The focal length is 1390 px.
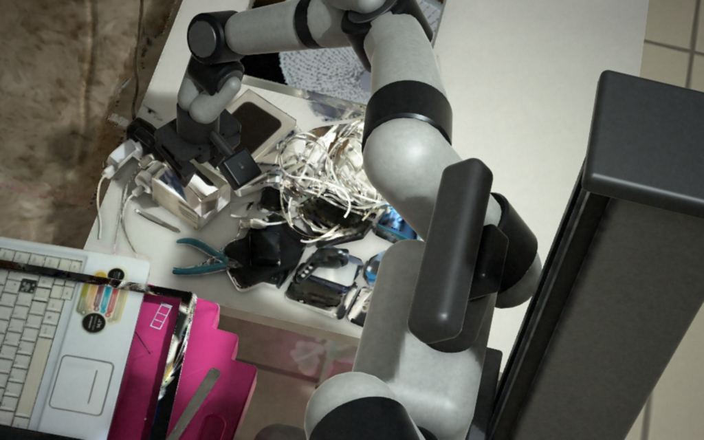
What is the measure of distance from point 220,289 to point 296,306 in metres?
0.111

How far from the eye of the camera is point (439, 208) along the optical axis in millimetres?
1201

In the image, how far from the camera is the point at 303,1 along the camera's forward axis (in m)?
1.637

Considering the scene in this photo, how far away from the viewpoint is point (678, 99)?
1039 mm

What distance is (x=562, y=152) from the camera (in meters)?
2.191

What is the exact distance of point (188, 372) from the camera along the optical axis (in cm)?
171.4

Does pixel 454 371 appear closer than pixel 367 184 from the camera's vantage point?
Yes

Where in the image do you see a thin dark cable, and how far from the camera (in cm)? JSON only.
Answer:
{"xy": [137, 75], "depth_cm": 219.0}

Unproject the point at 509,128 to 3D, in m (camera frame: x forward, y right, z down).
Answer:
(2.208, 0.249, -0.144)

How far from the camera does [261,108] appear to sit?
205.4 centimetres

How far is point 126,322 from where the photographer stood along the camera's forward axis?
1.706 m

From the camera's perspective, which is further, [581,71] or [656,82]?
[581,71]

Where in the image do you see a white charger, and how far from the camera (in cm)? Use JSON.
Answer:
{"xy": [125, 152], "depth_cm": 206.0}

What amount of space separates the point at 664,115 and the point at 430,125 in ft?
1.117

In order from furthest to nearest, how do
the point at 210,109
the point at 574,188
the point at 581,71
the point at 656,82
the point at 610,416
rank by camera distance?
the point at 581,71, the point at 210,109, the point at 610,416, the point at 574,188, the point at 656,82

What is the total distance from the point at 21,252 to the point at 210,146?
0.939 feet

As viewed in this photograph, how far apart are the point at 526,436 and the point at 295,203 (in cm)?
84.1

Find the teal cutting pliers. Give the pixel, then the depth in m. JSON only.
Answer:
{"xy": [209, 269], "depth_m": 1.986}

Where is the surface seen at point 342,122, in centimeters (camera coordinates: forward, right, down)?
(218.1, -1.6, -15.2)

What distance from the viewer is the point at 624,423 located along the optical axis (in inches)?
49.27
